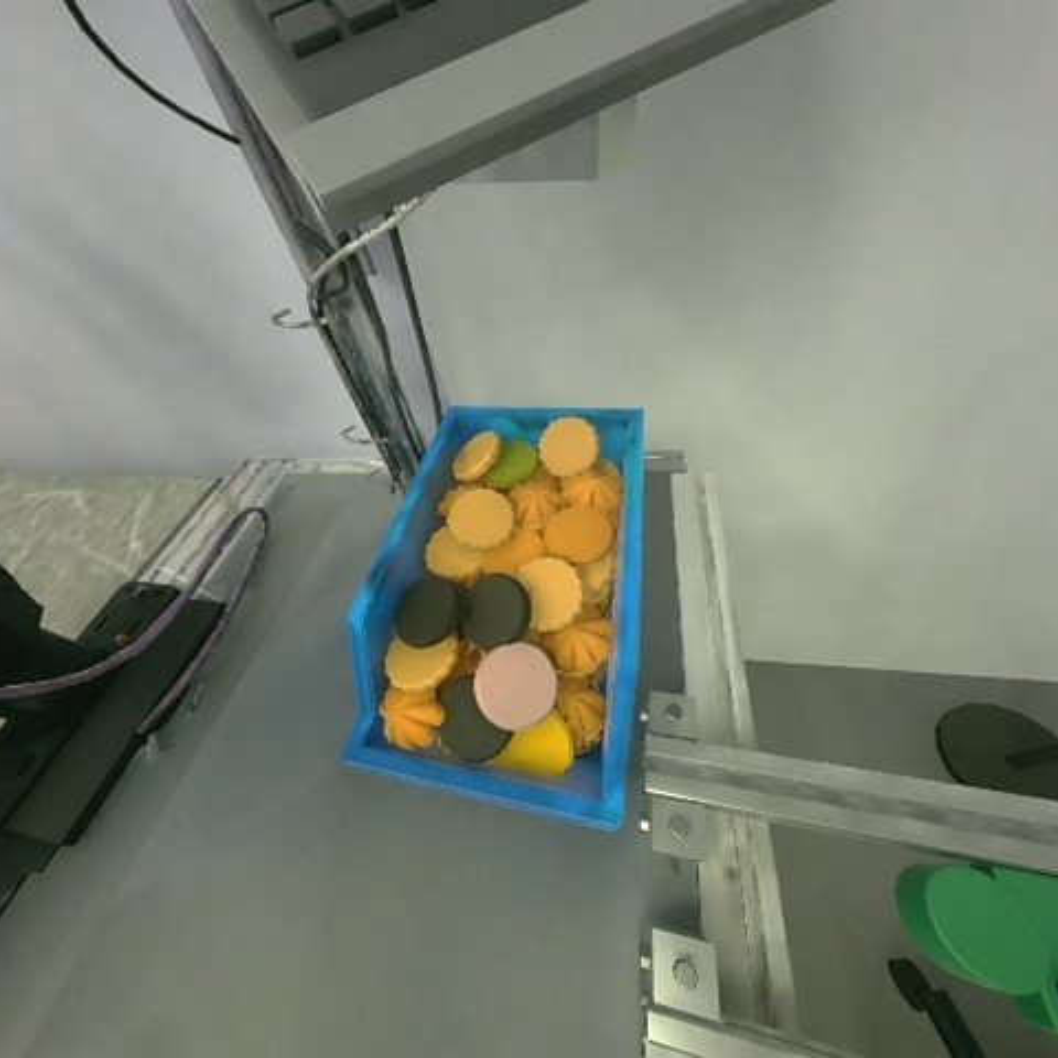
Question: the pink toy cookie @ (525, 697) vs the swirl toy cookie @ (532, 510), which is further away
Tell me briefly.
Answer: The more distant is the swirl toy cookie.

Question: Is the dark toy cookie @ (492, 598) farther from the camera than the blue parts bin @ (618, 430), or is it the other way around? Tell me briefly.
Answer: The blue parts bin sits farther back.

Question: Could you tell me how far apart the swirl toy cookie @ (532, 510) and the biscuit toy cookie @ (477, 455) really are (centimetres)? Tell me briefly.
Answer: Around 6.4 cm.

